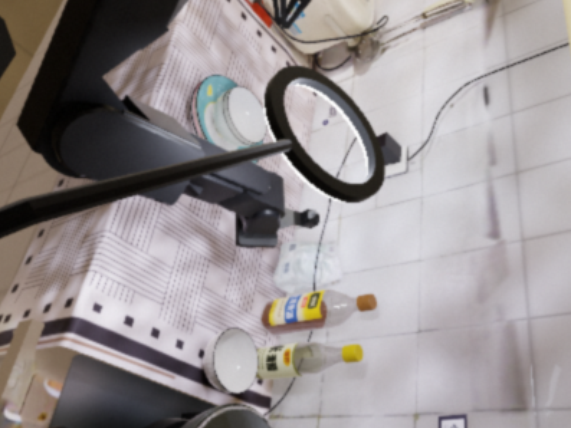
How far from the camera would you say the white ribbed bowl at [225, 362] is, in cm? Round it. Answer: Approximately 103 centimetres.
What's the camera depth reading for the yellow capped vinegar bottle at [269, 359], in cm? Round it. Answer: The depth is 105 centimetres.
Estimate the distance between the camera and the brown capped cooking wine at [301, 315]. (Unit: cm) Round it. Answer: It's about 108 centimetres away.
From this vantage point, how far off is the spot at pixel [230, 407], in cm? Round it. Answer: 89 centimetres from the camera.
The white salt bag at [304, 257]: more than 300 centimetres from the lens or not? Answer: no
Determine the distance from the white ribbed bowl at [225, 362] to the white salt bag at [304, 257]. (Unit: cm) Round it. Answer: About 29 centimetres, straight-line.
